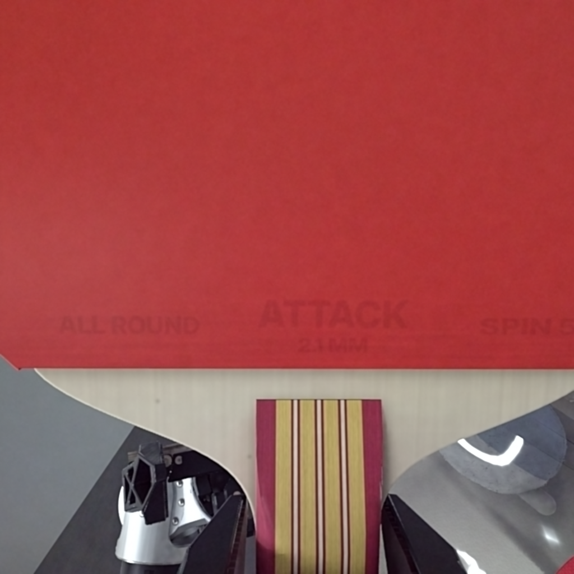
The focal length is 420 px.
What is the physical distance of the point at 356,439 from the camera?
7.6 cm

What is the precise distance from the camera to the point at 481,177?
2.76 inches

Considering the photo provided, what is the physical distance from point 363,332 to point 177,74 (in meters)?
0.052

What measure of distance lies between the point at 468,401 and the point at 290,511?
0.125 ft

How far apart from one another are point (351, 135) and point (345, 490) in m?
0.061

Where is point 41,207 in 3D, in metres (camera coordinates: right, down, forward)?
(-0.041, -0.013, 0.070)

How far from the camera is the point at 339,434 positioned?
7.6 centimetres

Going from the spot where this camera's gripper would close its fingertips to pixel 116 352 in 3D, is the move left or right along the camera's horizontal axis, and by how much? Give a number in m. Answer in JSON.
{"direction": "left", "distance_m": 0.035}

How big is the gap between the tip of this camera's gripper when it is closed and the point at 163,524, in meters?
0.238

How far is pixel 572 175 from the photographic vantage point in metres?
0.070

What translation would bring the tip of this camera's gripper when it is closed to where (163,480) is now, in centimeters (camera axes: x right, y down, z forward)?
(-4.6, 1.6, 4.6)

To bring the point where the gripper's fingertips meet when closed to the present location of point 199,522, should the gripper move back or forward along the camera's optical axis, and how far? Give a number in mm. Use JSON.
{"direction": "forward", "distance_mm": 190}

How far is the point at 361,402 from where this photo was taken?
0.077m

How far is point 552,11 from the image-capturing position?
6.7 cm

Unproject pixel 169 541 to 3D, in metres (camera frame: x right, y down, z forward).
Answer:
(-0.078, 0.170, 0.281)

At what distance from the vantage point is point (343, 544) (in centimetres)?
7.3

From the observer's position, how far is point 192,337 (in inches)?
2.85

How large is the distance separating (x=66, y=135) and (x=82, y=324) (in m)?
0.031

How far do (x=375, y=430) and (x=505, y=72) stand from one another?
0.211 ft

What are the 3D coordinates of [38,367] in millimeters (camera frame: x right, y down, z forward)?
(-43, 14, 73)

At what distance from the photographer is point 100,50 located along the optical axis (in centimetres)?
6.7

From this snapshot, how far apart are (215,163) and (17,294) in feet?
0.131
